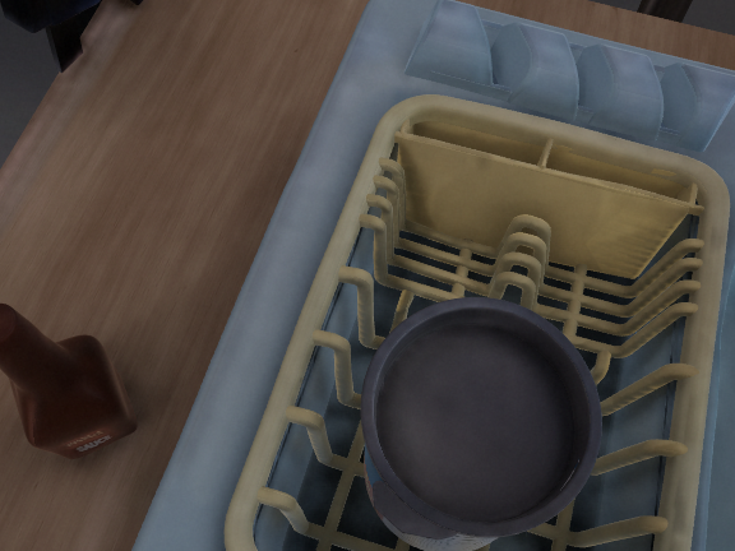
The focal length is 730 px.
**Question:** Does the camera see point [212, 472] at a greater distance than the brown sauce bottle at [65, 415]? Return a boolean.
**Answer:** false

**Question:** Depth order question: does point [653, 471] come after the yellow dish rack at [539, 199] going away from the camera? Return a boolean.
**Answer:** false

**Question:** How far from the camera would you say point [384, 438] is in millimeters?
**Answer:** 204

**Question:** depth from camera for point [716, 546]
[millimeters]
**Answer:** 272

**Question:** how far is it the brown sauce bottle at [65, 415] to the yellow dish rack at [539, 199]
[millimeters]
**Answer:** 191

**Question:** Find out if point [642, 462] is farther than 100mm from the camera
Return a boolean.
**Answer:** true

